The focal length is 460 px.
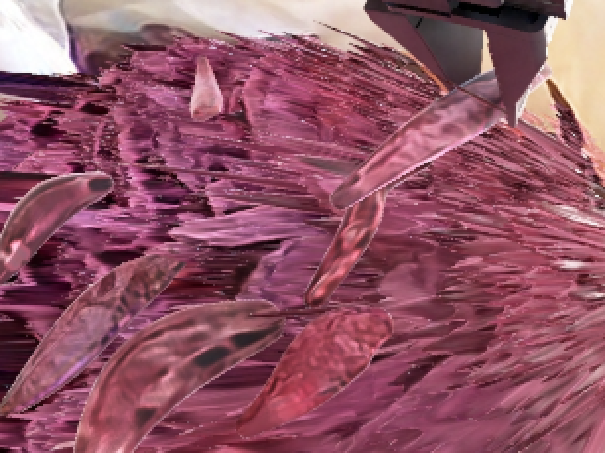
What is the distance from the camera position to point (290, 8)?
1.273ft

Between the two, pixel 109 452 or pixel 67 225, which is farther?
pixel 67 225

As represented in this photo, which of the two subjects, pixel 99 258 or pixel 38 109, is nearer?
pixel 99 258

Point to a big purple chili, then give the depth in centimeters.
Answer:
(123,296), 21.1 centimeters

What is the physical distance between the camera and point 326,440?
0.727ft

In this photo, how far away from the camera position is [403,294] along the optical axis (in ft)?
0.860

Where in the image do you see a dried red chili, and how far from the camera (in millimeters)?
(211, 103), 253 millimeters

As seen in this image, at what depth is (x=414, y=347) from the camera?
23.8 centimetres

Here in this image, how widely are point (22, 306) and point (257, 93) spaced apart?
0.221 metres

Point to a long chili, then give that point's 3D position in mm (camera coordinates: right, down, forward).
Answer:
(410, 146), at (39, -29, 161)

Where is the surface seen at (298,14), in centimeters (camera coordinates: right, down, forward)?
(-0.4, -19.6, 39.5)

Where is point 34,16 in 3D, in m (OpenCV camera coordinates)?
(-0.210, -0.166, 0.293)

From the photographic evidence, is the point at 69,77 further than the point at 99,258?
Yes

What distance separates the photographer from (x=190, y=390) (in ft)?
0.579

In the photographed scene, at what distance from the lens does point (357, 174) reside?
0.543 feet

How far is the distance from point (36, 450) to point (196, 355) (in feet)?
0.330

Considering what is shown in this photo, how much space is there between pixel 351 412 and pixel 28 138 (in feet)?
0.957

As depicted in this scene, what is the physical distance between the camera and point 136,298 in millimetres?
214

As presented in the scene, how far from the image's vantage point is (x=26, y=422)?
7.33 inches

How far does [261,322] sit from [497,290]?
4.98 inches
